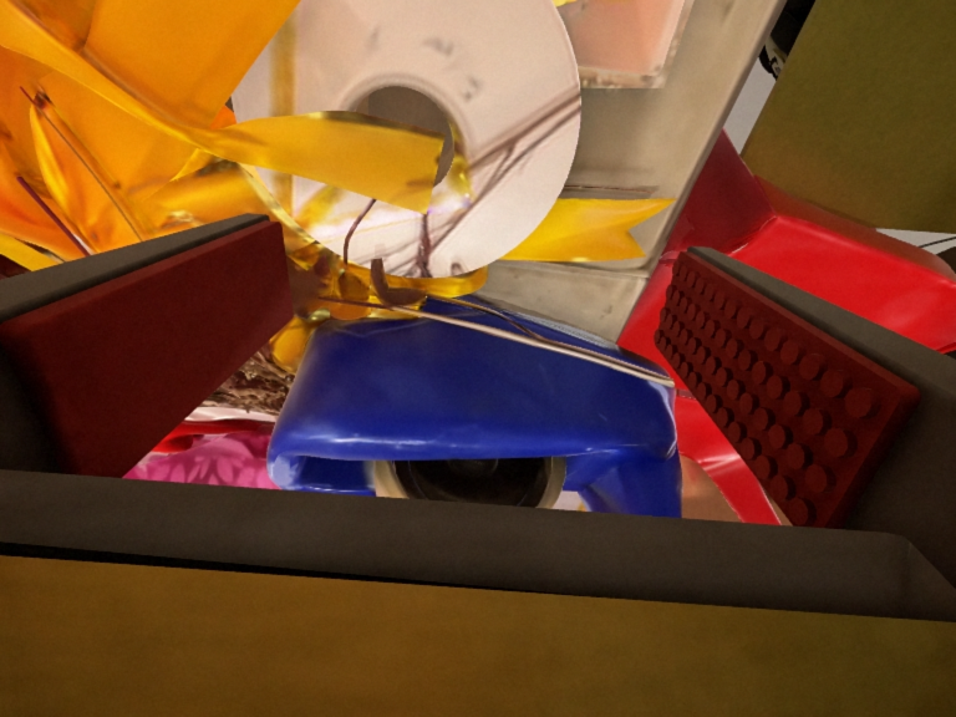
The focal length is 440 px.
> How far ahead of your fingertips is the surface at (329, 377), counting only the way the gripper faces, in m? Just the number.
0.057
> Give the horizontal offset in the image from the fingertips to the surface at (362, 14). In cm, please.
left by 3.2
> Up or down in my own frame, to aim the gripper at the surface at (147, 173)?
up
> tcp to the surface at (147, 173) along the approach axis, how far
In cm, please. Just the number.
6.2
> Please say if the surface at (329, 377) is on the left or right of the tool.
left
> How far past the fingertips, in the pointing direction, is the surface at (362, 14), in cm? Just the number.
4.2
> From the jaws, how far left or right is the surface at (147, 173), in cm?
left by 11.9
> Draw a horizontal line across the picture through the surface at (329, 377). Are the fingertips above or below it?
above
